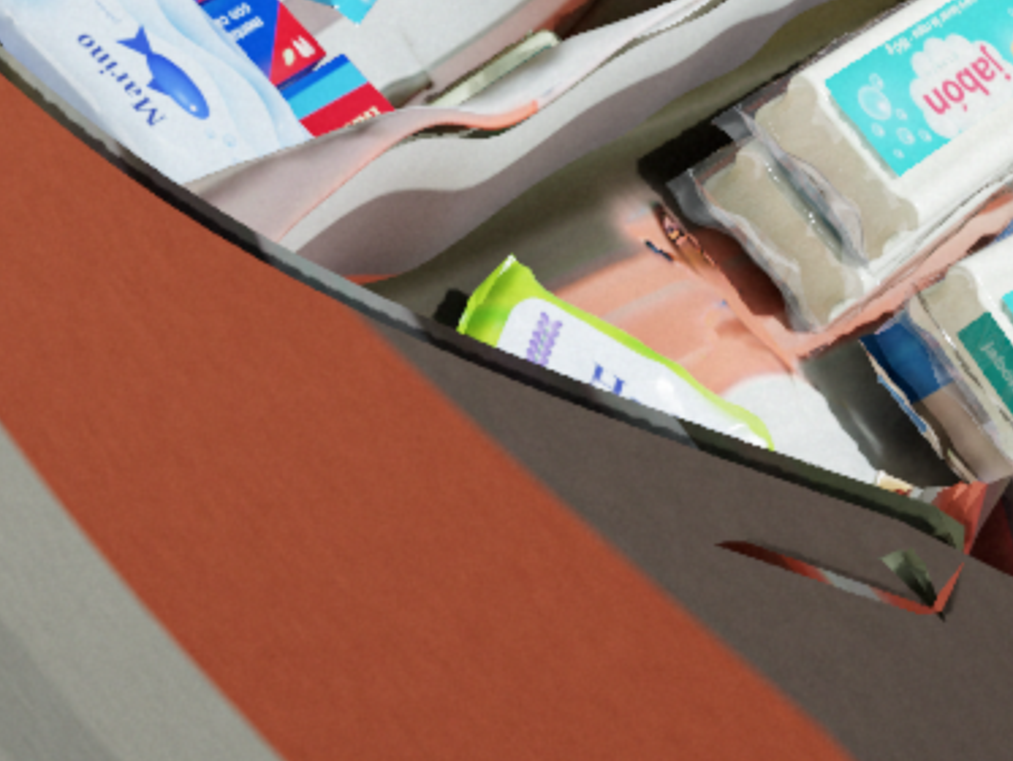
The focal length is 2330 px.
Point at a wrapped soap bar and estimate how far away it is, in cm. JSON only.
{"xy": [984, 112], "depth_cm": 69.9}
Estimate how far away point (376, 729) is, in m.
0.275
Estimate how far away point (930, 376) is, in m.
0.681
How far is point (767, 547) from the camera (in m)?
0.257
